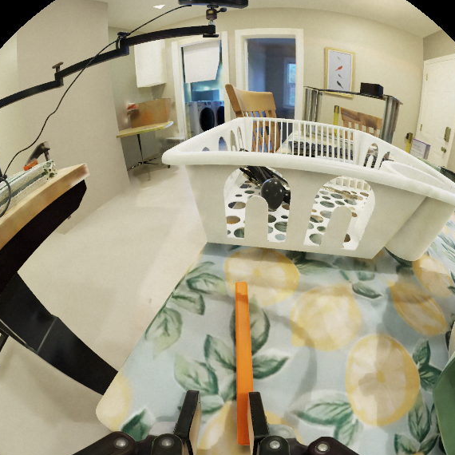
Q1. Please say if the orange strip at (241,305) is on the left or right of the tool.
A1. right

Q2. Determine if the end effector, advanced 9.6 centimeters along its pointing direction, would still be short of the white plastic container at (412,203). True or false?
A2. false

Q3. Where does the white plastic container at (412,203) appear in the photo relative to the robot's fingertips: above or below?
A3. above

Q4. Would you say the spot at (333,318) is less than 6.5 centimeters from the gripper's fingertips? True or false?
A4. false

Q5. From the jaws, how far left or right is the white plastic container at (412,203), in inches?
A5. right 6.8 inches

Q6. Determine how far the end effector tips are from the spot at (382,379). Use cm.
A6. approx. 12.4 centimeters

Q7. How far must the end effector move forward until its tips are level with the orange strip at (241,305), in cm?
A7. approx. 6.8 centimeters

